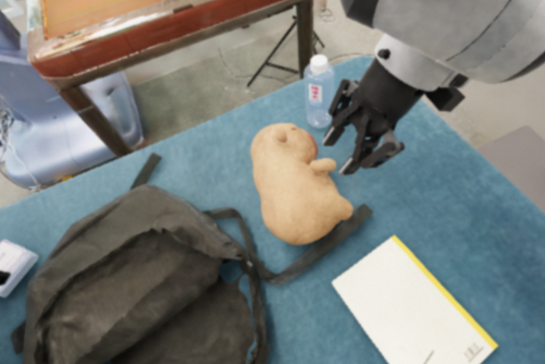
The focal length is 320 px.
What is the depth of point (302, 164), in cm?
52.9
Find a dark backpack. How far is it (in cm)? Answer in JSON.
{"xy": [88, 307], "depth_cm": 43.7}
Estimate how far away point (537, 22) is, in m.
0.213
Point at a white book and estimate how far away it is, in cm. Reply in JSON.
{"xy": [428, 358], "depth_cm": 46.2}
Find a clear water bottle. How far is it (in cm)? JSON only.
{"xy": [313, 92], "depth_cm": 60.3}
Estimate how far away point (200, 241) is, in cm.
55.1
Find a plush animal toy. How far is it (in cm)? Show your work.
Location: (302, 204)
Edges: (273, 124), (318, 239)
Apparent size = sqrt((318 - 273)^2 + (239 - 124)^2) = 123 px
Real size: about 20.2 cm
Depth = focal length * real size / apparent size = 320 * 20.2 / 123 = 52.6 cm
